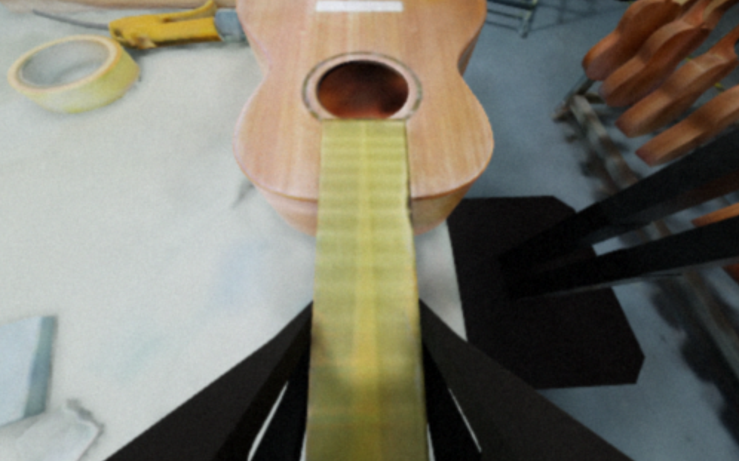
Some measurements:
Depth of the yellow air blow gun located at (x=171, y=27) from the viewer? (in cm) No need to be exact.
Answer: 25 cm
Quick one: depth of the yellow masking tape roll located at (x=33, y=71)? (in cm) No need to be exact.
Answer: 22 cm
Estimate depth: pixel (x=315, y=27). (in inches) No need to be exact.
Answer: 7 in
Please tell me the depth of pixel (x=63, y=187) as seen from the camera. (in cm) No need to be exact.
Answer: 19 cm
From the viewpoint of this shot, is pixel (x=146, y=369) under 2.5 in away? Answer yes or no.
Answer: No
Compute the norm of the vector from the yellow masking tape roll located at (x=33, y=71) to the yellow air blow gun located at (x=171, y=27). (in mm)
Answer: 136 mm
